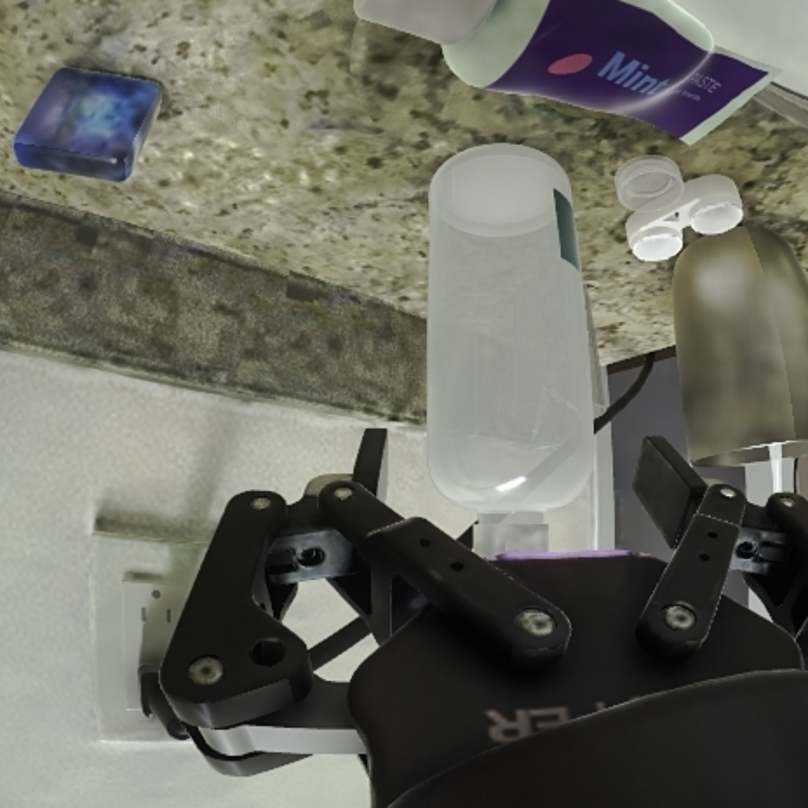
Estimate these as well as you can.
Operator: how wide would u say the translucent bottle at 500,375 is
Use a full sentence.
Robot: Edge to edge, the translucent bottle at 500,375 spans 56 millimetres.
